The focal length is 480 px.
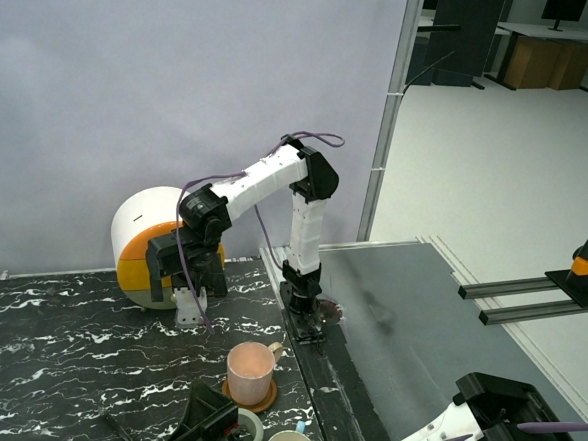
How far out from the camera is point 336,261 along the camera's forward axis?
55.00 inches

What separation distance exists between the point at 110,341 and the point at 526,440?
86.9 cm

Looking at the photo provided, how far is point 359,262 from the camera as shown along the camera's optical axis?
1.41 meters

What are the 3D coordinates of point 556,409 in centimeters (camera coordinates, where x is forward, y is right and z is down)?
(102.8, 56.4, 40.4)

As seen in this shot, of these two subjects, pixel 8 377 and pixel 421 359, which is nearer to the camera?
pixel 8 377

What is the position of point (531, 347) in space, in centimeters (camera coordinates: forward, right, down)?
(118.7, 58.7, 31.3)

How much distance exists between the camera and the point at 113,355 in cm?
102.1

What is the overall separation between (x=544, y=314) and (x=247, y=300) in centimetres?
79.1

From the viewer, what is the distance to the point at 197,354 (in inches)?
41.25

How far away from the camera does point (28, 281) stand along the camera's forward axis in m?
1.19

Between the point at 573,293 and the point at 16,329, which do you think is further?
the point at 573,293

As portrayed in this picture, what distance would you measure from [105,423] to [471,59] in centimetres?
128.6

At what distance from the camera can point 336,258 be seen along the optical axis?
141.1cm

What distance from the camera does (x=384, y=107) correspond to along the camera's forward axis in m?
1.30

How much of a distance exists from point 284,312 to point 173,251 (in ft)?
1.50

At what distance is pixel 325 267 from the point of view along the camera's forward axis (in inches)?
53.80

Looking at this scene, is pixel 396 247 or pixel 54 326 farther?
pixel 396 247
